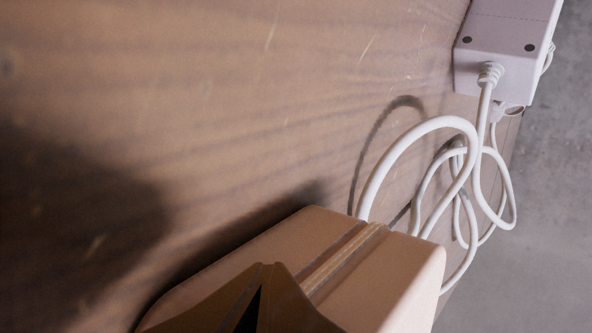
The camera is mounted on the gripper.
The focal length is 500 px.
Input: Estimate the distance between the camera and the spot at (298, 9).
Output: 5.4 inches.
Input: Estimate the distance between the camera and the white power strip cord near (472, 165).
Output: 11.4 inches.
Input: Estimate the distance between the camera and the spot at (241, 135).
Output: 5.1 inches.
Input: Estimate the distance between the camera and the spot at (468, 201).
Output: 14.2 inches.
Input: Estimate the distance between the camera and the spot at (227, 252).
Output: 5.4 inches.
